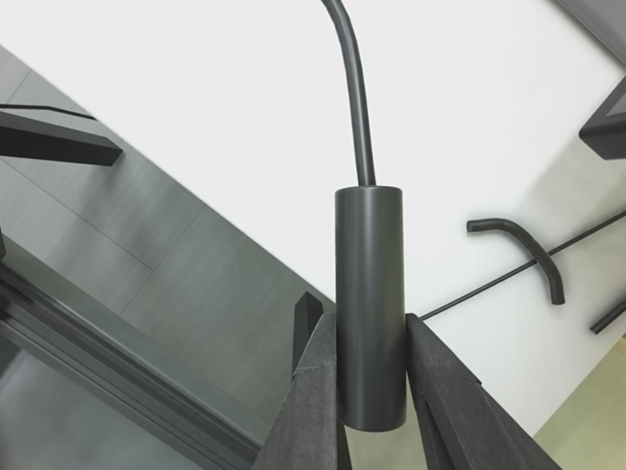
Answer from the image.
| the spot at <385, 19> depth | 23 centimeters |
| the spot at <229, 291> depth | 99 centimeters |
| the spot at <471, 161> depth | 24 centimeters |
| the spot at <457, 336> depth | 26 centimeters |
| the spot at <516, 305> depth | 26 centimeters |
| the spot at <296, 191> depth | 24 centimeters |
